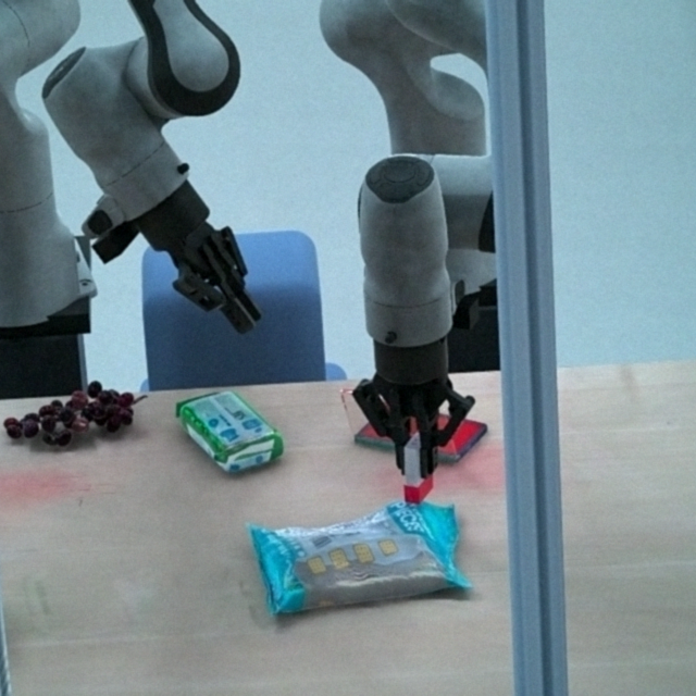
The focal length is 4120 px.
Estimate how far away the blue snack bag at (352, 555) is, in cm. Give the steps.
Physical size ≈ 21.4 cm
Endpoints: (261, 569), (457, 541)
Size in the image = √((457 - 261)² + (569 - 541)²) = 198 px
Distance = focal length · physical size / size in the image = 4120 · 21.4 / 198 = 445.3 cm
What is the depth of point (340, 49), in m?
4.618
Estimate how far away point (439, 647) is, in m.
4.126
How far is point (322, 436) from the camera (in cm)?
451.7
